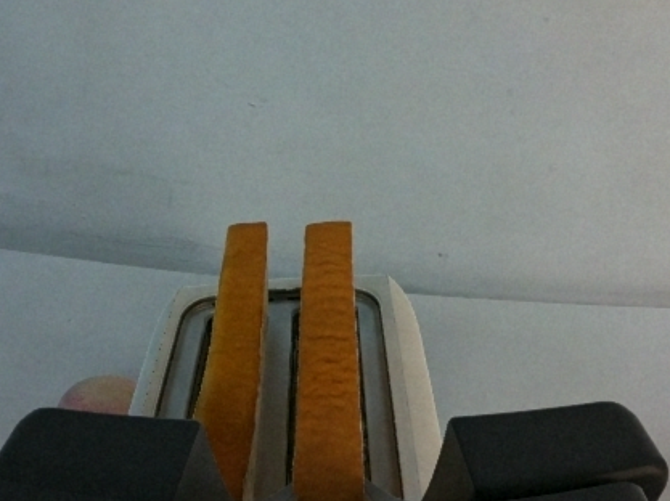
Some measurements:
How far does point <124, 381> lie from the point of view of this shot?
a: 0.341 m
b: 0.636 m
a
Distance from camera to point <166, 175>: does it exceed 0.3 m?
a: No
b: Yes
b
Quick check: how far is point <595, 405> from point <567, 427>?
0.005 m
how far is point <124, 381> from point <474, 352> in real life
a: 0.580 m
b: 0.273 m
b
In this image, is point <596, 336> over 0.2 m away from the camera?
a: Yes
b: No
a
Which is the far one, point <474, 352> or point <354, 2>?
a: point <474, 352>
b: point <354, 2>
a
What's the z-distance of point <595, 405> from the camera?
a: 0.032 m
b: 0.047 m
b
Please determine how far apart point <596, 336> and point <166, 175> are.
a: 0.420 m
b: 0.299 m
c: 0.590 m
a
